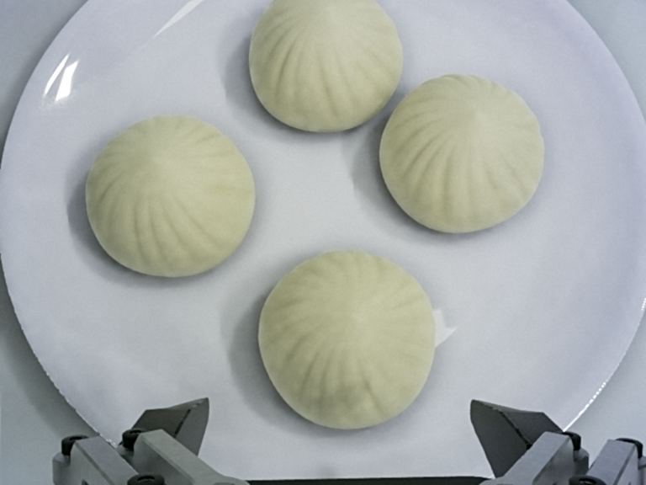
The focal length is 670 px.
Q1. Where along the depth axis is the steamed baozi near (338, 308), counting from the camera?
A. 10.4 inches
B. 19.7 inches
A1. A.

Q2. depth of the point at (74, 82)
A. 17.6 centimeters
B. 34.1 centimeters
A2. B.

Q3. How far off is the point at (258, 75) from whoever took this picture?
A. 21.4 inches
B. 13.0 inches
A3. B.

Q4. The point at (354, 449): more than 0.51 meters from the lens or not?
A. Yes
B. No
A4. B.

